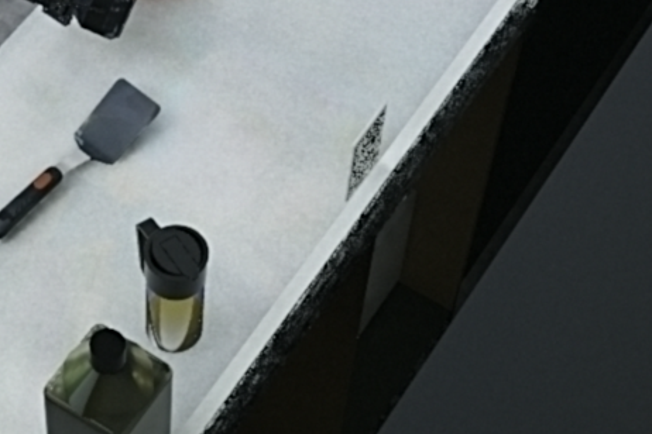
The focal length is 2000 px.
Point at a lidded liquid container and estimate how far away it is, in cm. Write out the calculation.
Pixel: (181, 331)
Opposite edges: (145, 316), (203, 320)
Size in pixels = √((203 − 145)² + (320 − 316)²) = 58 px
Physical size ≈ 6.8 cm
Distance = focal length × physical size / size in pixels = 2000 × 6.8 / 58 = 234.5 cm
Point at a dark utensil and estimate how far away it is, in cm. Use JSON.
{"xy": [117, 110], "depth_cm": 257.9}
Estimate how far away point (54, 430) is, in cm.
216.1
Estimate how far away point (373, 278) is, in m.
3.19
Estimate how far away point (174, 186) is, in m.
2.54
